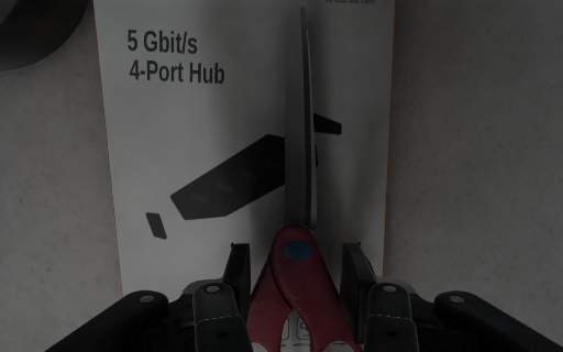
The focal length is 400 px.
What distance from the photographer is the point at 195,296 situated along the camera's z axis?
11.8cm

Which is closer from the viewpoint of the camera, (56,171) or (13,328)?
(56,171)

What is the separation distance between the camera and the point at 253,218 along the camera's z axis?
0.606 ft

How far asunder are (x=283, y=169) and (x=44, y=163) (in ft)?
0.457

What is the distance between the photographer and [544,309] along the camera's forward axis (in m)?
0.239

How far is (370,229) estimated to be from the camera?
185mm

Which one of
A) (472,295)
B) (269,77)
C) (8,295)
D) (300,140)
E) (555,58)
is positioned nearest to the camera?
(472,295)

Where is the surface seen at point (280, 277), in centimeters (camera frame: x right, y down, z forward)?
(0.0, 4.1, 16.0)

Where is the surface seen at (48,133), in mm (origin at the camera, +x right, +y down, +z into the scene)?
(-127, -23, 219)

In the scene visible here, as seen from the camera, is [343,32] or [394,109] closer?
[343,32]

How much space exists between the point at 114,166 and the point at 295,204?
8.5cm

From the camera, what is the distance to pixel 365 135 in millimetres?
176

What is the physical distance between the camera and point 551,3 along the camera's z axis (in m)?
0.204

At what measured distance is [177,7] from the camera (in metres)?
0.166

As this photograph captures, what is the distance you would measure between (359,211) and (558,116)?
0.417 ft

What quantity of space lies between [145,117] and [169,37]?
0.035 meters

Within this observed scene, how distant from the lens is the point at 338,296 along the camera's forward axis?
162mm
